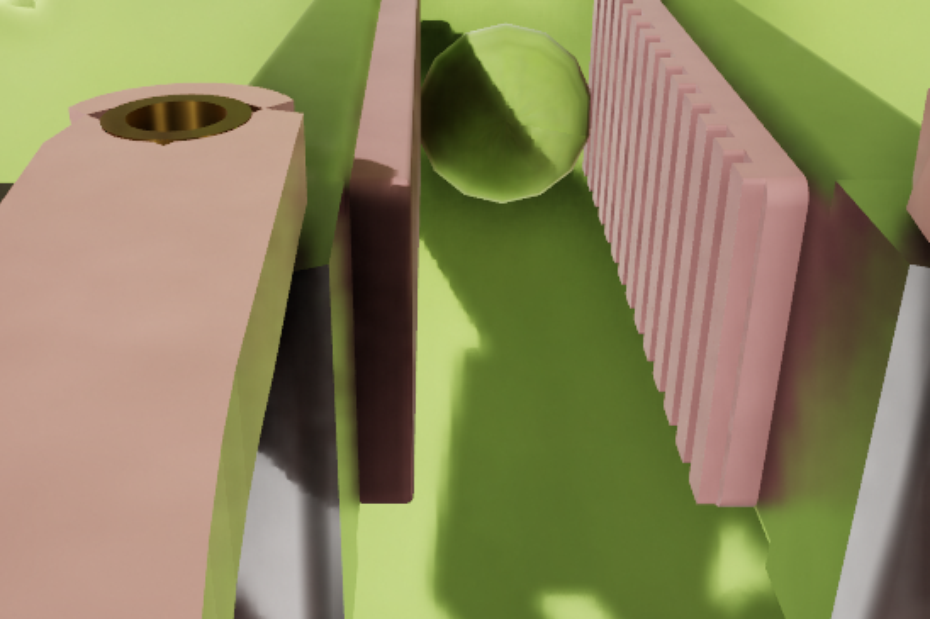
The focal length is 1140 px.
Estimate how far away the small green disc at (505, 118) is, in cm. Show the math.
Actual size ~ 1.6 cm
Edge pixels: (505, 23), (505, 201)
Size in the image = 201 - 23 = 178 px
Depth = focal length * actual size / size in the image = 1140 * 1.6 / 178 = 10.2 cm
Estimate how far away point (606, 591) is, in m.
0.135
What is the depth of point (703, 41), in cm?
7.7
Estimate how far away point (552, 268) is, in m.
0.125
